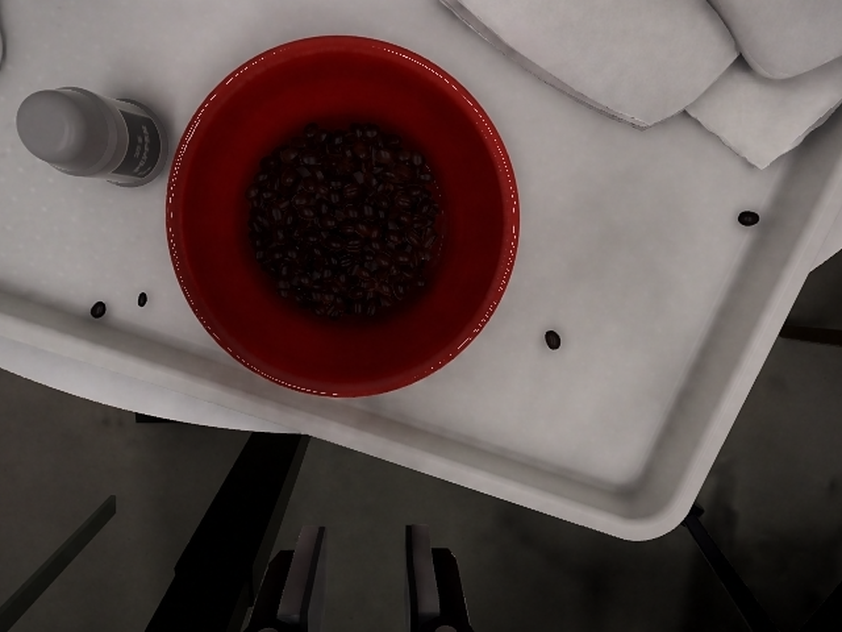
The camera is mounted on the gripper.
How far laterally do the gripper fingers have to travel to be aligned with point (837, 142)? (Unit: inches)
Right 9.2in
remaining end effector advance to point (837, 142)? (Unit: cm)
~14.4cm
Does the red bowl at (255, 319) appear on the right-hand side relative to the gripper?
No
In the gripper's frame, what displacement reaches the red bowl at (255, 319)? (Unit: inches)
Left 2.4in; up 1.7in; forward 5.2in
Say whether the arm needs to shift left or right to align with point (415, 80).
Right
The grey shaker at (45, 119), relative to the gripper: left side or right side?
Left
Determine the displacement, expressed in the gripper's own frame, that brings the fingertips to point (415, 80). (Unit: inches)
Right 0.7in; up 6.0in; forward 4.5in
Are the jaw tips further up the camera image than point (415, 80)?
No
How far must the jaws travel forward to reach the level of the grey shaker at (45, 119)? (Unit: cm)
~9.2cm
